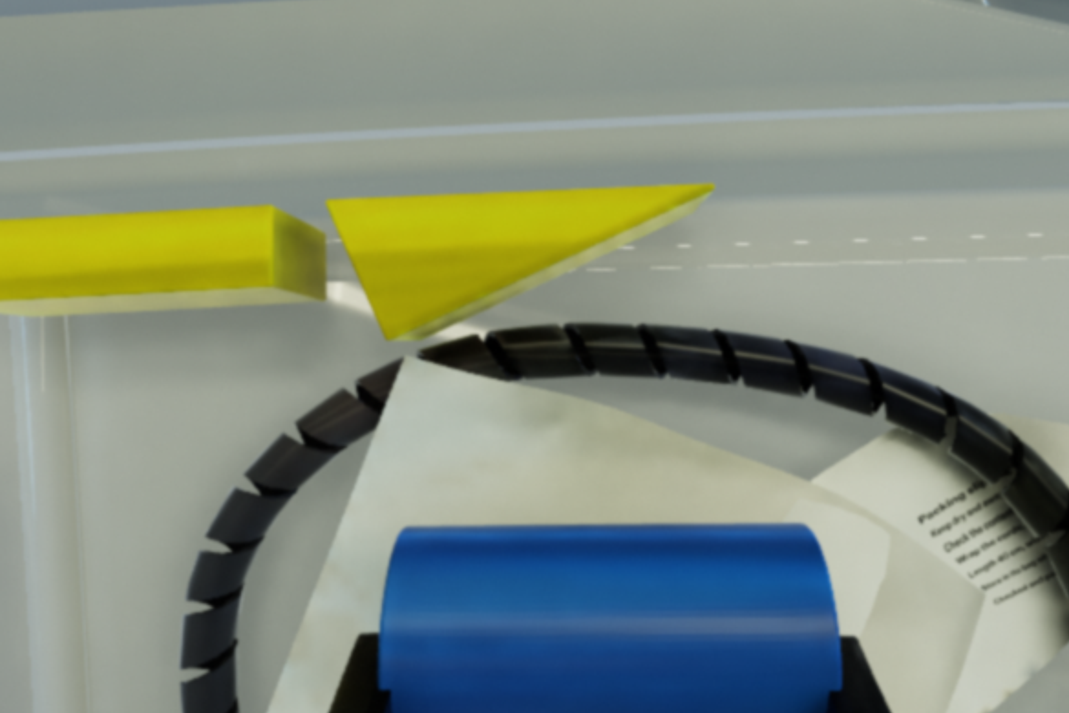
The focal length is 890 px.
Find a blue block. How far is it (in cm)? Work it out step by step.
Position in the image: (510, 627)
Edges: (378, 636), (838, 632)
Span in the image = sqrt((838 - 378)**2 + (636 - 632)**2) = 460 px
Physical span ~ 5.9 cm
Distance from the camera = focal length * physical span / span in the image = 890 * 5.9 / 460 = 11.4 cm
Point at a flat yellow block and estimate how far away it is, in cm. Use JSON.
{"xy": [99, 249], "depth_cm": 14.8}
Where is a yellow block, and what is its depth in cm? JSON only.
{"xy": [518, 236], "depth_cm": 14.6}
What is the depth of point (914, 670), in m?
0.17
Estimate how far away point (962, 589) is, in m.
0.17
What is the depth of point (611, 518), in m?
0.17
